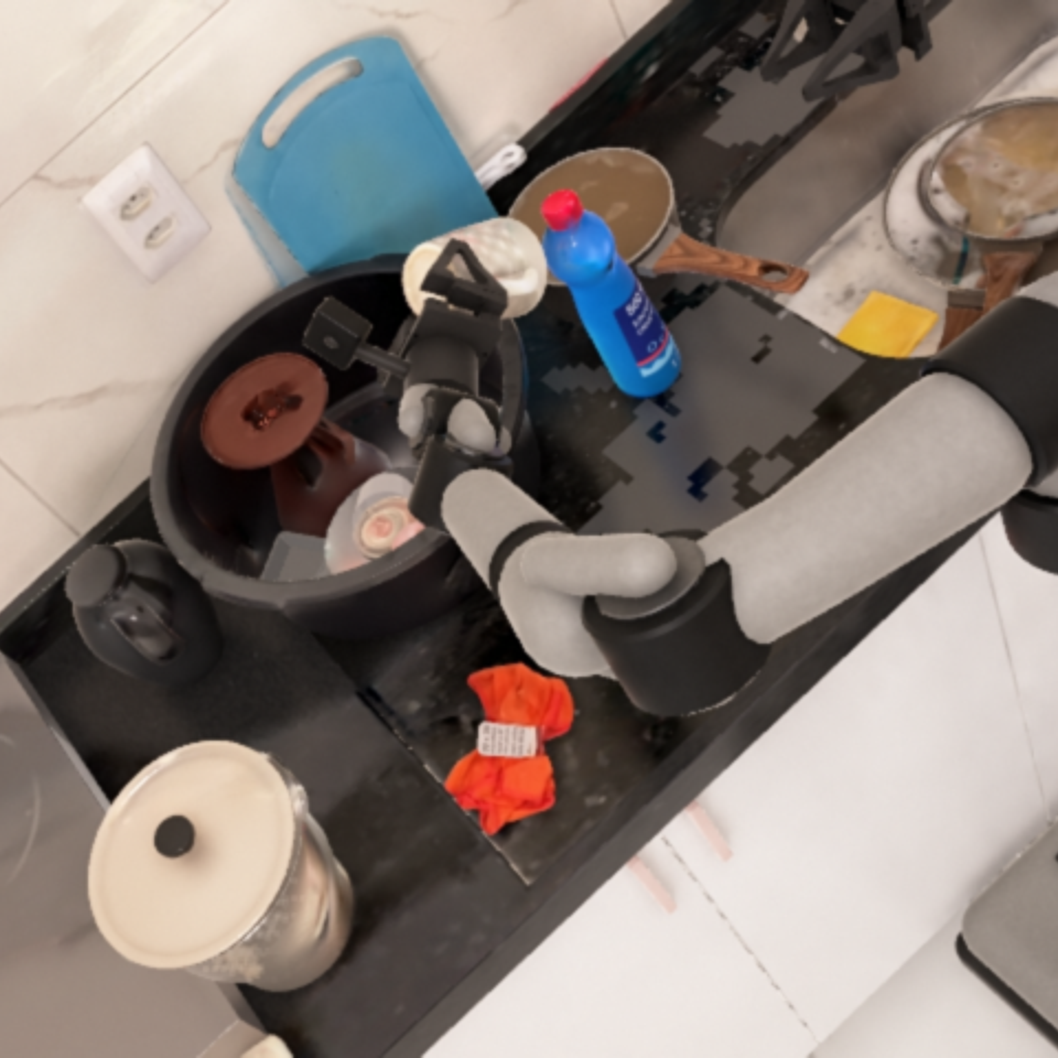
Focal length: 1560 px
[request] Could you estimate how far the reddish-brown funnel-shaped container at <245, 428> is from the camera? Reply in plain English.
[reply] 1.49 m or so.
